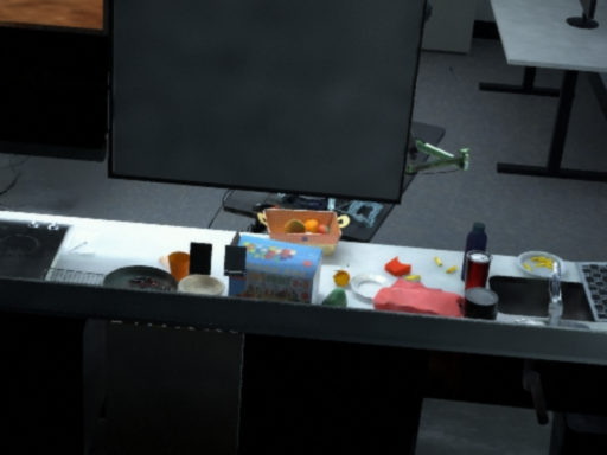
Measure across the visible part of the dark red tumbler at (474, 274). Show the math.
Real span ≈ 8.1 cm
Edge pixels: (464, 274), (488, 276)
Apparent span = √((488 − 464)² + (276 − 274)²) = 24 px
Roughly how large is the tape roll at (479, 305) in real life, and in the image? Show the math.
Real span ≈ 11.0 cm
Edge pixels: (463, 299), (496, 305)
Apparent span = √((496 − 463)² + (305 − 299)²) = 34 px
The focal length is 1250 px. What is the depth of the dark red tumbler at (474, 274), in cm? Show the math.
Distance = focal length × real span ÷ apparent span = 1250 × 8.1 ÷ 24 = 421.9 cm
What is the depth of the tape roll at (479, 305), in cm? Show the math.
Distance = focal length × real span ÷ apparent span = 1250 × 11.0 ÷ 34 = 404.4 cm
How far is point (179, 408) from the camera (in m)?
4.27
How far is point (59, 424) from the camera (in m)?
4.45
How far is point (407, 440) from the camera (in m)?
4.33
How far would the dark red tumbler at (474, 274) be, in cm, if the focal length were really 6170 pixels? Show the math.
Distance = focal length × real span ÷ apparent span = 6170 × 8.1 ÷ 24 = 2082.4 cm
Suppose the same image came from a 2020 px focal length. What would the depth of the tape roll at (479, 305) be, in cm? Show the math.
Distance = focal length × real span ÷ apparent span = 2020 × 11.0 ÷ 34 = 653.5 cm
